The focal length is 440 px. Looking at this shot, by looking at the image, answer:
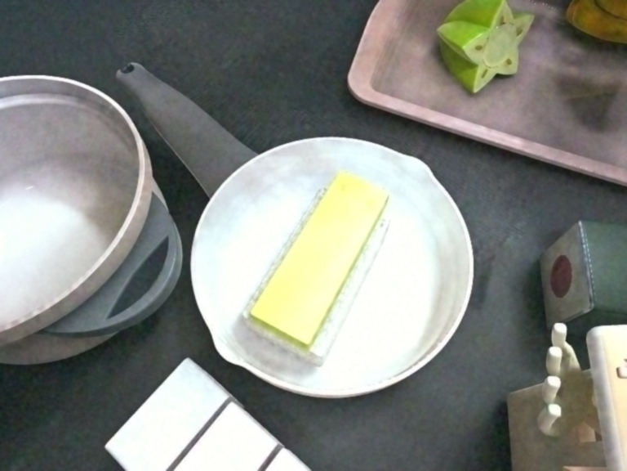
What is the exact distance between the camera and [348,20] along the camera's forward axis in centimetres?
29.4

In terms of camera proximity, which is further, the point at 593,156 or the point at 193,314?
the point at 593,156

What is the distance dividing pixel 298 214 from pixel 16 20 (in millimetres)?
247

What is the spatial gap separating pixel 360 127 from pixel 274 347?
134 millimetres

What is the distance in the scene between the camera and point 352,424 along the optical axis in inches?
7.05

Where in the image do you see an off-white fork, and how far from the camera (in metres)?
(558, 419), 0.108 metres

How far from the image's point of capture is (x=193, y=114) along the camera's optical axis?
20.8 centimetres

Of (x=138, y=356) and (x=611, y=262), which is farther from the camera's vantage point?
(x=138, y=356)

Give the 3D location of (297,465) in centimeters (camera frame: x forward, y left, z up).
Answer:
(13.9, 0.5, -7.3)

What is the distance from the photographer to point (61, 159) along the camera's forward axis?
226 millimetres

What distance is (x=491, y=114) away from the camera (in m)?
0.25

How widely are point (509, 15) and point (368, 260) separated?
0.16 m

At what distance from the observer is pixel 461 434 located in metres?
0.18

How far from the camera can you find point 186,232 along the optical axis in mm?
220

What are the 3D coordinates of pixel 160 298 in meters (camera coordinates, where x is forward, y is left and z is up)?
(0.153, 0.054, -0.022)

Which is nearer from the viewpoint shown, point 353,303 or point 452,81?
point 353,303

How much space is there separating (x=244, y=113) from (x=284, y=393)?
158 mm

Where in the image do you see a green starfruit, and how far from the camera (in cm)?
[491, 48], 23.9 cm

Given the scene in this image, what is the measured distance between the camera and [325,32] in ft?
0.94
